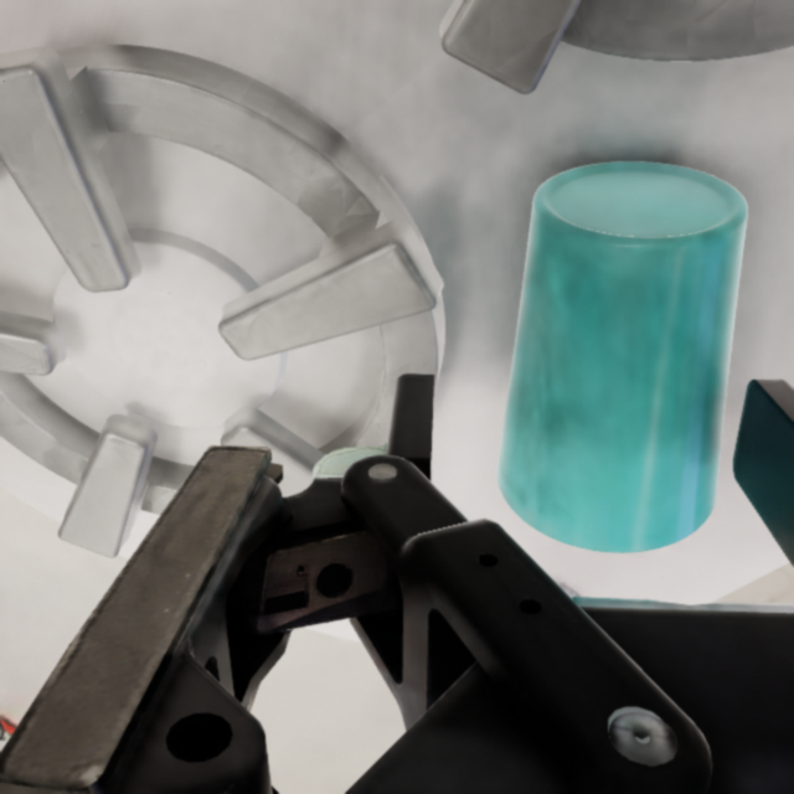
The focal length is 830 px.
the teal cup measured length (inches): 3
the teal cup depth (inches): 6
